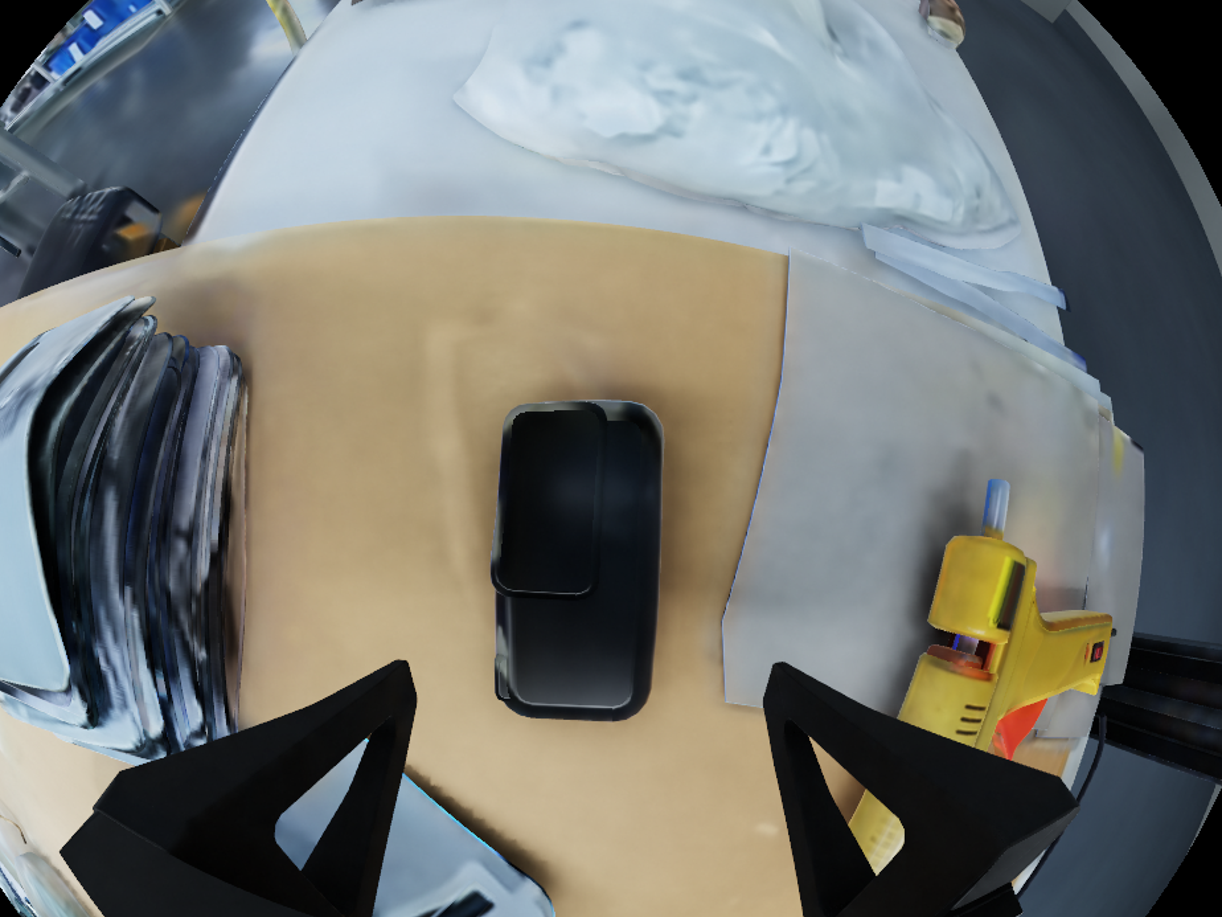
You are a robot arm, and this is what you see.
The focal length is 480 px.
Need depth of the black case located at (587, 494) from the camera.
Options: 108mm | 216mm | 153mm
153mm
With the gripper opened to 78mm, will the black case located at (587, 494) fit between the fingers?
Options: No | Yes
Yes
Please report the distance between the lens and the yellow hot glue gun located at (980, 660).
Options: 270mm | 137mm
137mm
how long is the black case located at (587, 494)
Options: 228mm | 106mm
106mm
Estimate how far the black case located at (587, 494) lies from the yellow hot glue gun located at (980, 660) in the physical scene.
Options: 63mm | 274mm | 103mm | 168mm
168mm
